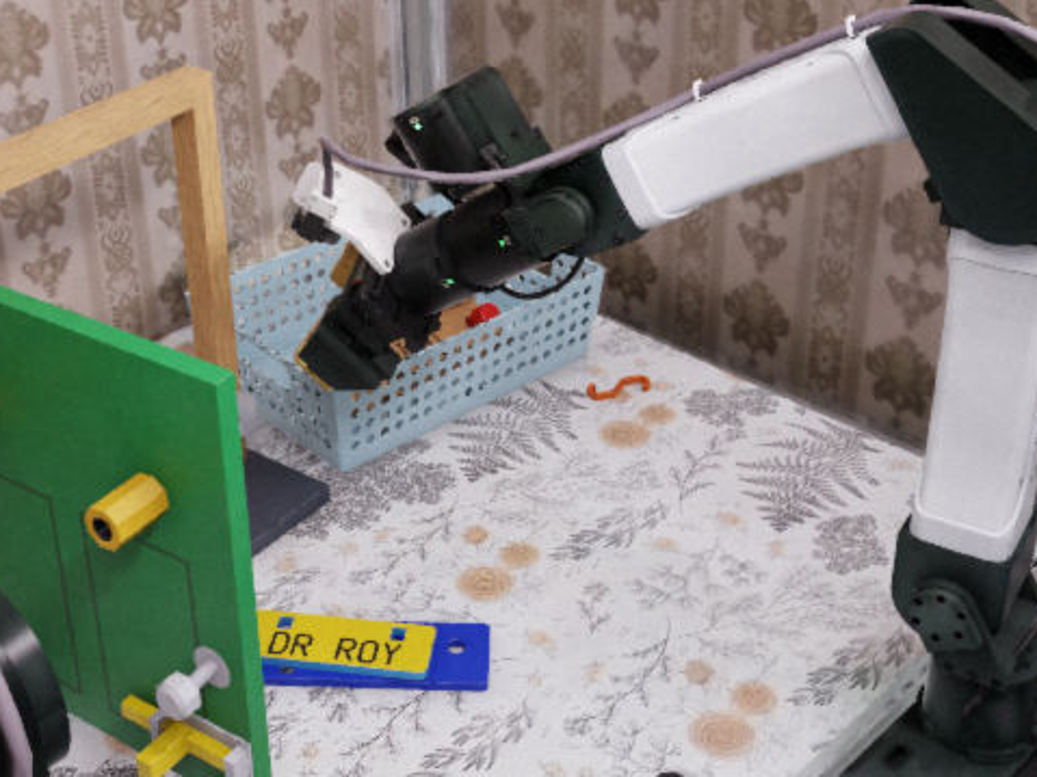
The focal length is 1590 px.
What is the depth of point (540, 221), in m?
0.92
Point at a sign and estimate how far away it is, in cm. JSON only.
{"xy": [444, 665], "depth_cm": 102.5}
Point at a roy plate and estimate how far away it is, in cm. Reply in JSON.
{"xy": [364, 637], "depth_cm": 104.1}
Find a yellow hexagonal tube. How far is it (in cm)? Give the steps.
Position in the image: (107, 522)
Opposite edges: (92, 536), (159, 487)
Size in the image = √((159 - 92)² + (536 - 487)²) = 83 px
Real size ≈ 4.2 cm
Distance from the camera = focal length × real size / size in the image = 1590 × 4.2 / 83 = 80.5 cm
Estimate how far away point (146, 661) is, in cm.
90.0
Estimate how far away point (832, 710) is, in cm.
98.7
